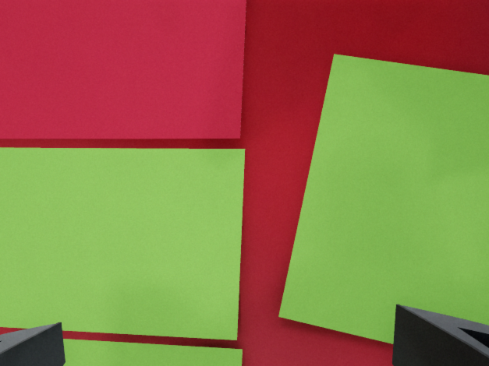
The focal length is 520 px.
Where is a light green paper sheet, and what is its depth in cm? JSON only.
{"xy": [44, 253], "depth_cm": 20.5}
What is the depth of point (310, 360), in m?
0.184
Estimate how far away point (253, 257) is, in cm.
19.5
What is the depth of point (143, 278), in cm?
19.7
